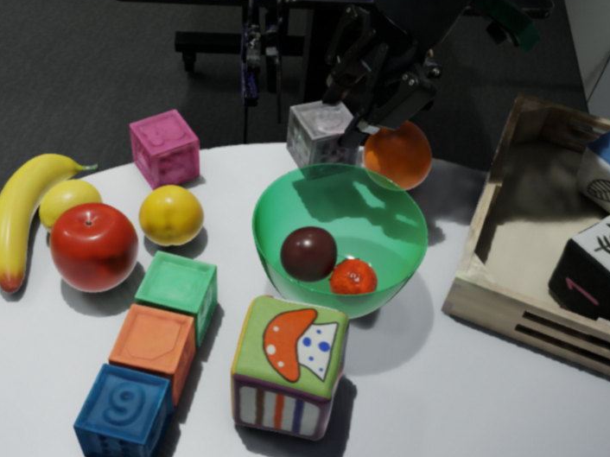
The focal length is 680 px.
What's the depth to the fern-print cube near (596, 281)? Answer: 601 mm
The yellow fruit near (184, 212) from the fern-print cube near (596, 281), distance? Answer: 373 mm
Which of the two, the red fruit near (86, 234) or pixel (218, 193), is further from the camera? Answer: pixel (218, 193)
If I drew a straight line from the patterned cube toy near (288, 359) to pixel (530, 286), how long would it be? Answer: 289 mm
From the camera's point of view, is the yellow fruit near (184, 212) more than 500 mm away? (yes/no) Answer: yes
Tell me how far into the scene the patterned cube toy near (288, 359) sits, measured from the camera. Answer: 499 mm
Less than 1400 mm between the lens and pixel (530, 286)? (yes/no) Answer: yes
